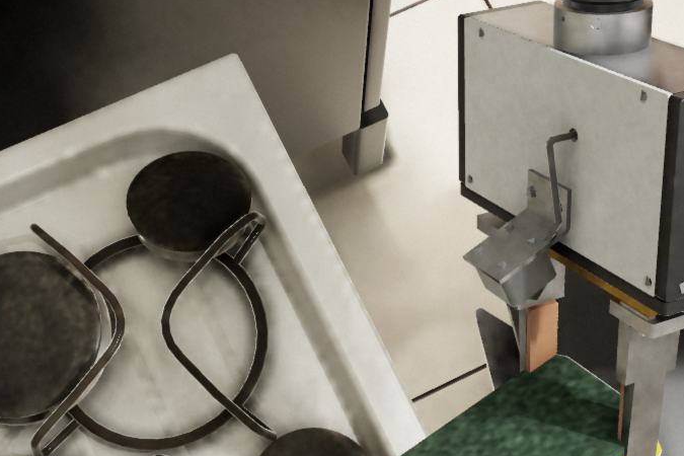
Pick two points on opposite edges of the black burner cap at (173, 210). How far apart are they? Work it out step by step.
Actual size ≈ 7.5 cm
Edge pixels: (141, 241), (227, 161)
Apparent size = √((227 − 141)² + (241 − 161)²) = 117 px
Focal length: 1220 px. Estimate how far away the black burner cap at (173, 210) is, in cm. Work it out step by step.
Distance = focal length × actual size ÷ apparent size = 1220 × 7.5 ÷ 117 = 78.2 cm
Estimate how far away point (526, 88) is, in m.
0.49
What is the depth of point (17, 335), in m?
0.72
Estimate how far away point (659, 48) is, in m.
0.46
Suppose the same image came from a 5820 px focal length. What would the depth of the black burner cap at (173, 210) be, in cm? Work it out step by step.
Distance = focal length × actual size ÷ apparent size = 5820 × 7.5 ÷ 117 = 373.1 cm
